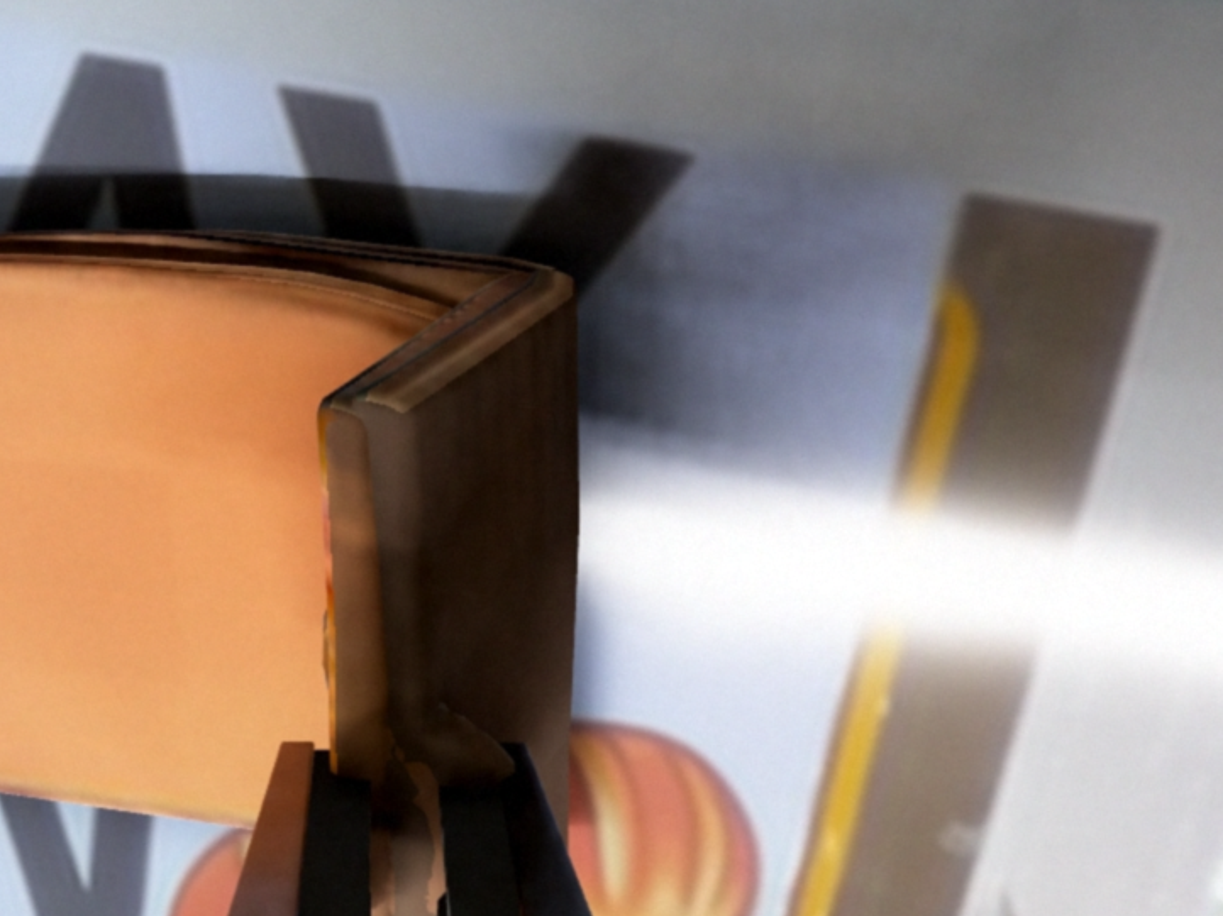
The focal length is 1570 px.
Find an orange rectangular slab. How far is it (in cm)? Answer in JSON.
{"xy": [256, 461], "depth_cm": 25.1}
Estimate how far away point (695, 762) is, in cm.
26.7
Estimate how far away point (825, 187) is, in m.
0.238
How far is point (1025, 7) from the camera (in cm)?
22.4
